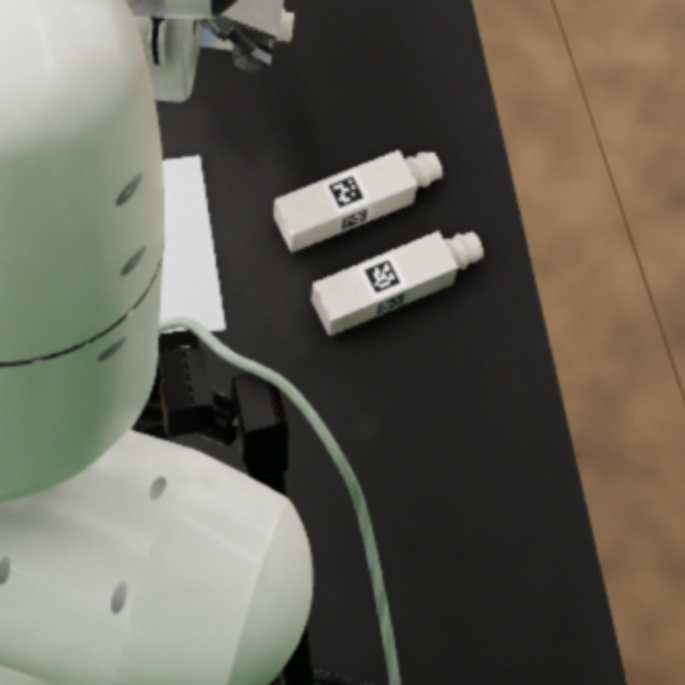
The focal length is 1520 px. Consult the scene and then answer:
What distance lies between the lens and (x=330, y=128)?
1150 millimetres

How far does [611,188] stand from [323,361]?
0.976m

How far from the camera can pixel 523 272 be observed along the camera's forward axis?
1117mm

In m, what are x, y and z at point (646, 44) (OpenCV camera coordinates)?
(0.409, -0.401, 2.045)

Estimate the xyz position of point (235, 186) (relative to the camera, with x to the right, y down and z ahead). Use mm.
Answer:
(-80, -116, 1129)

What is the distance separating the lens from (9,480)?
0.520m

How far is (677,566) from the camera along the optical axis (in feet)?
5.904

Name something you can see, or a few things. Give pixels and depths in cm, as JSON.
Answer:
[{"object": "white rectangular block", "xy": [408, 266], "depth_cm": 107.9}]

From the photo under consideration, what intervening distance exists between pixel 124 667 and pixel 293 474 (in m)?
0.455

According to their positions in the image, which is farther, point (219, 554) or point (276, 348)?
point (276, 348)

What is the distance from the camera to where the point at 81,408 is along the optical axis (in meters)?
0.503

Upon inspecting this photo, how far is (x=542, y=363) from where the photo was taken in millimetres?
1093

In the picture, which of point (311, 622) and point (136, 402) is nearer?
point (136, 402)

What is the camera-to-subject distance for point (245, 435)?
2.490 feet

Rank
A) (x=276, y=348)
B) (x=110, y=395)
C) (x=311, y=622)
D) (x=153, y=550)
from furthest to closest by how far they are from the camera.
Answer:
(x=276, y=348)
(x=311, y=622)
(x=153, y=550)
(x=110, y=395)

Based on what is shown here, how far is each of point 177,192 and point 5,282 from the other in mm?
691

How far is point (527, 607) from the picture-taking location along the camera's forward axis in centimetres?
103.2

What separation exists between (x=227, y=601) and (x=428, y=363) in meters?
0.508
